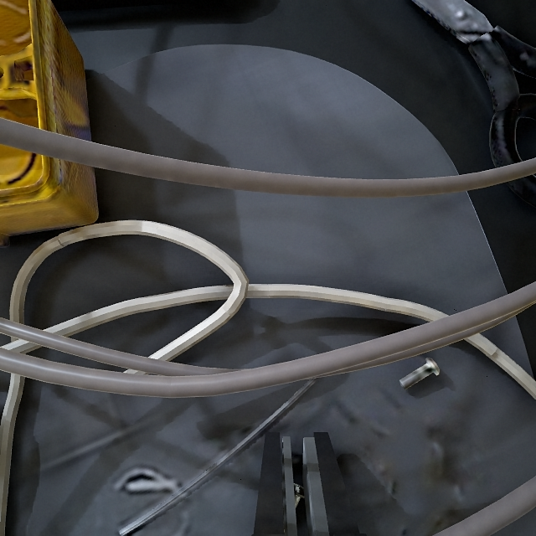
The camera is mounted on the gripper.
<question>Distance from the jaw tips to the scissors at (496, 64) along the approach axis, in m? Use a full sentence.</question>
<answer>The fingertips would come level with the scissors at (496, 64) after a forward move of 0.045m.</answer>
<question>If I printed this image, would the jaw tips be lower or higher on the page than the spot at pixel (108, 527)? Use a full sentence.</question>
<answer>The jaw tips are higher in the image.</answer>
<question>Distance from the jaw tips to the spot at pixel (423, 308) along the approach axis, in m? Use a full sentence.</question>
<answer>The fingertips would come level with the spot at pixel (423, 308) after a forward move of 0.013m.</answer>
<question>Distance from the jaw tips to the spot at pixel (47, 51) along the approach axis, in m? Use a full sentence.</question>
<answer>The fingertips would come level with the spot at pixel (47, 51) after a forward move of 0.009m.</answer>
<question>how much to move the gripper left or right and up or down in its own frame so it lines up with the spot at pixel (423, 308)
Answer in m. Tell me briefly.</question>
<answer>It's 0.037m right and 0.041m up in the gripper's frame.</answer>
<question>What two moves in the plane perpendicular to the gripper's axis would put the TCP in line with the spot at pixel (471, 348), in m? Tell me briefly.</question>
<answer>You'd move 0.054m right and 0.026m up.</answer>
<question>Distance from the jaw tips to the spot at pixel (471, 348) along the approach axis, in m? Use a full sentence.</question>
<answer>The fingertips would come level with the spot at pixel (471, 348) after a forward move of 0.017m.</answer>
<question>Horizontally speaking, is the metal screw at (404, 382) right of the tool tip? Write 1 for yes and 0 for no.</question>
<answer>1</answer>
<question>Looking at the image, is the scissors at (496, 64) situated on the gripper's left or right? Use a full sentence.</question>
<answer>To center on the scissors at (496, 64), the arm must translate right.</answer>
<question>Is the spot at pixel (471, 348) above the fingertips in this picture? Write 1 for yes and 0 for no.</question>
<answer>1.</answer>
